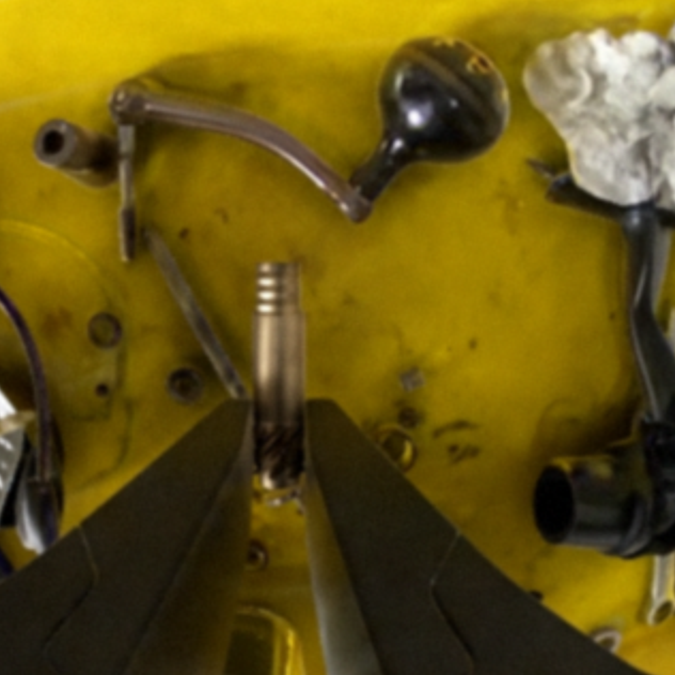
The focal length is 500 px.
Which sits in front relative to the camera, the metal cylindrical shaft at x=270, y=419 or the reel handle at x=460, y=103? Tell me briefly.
Looks like the metal cylindrical shaft.
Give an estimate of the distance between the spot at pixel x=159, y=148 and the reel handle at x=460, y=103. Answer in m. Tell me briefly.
That's roughly 0.08 m.
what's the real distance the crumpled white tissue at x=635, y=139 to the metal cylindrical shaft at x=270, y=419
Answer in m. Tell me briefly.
Estimated: 0.12 m.
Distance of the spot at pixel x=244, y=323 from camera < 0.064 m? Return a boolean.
false
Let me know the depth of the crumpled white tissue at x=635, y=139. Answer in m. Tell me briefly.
About 0.11 m.
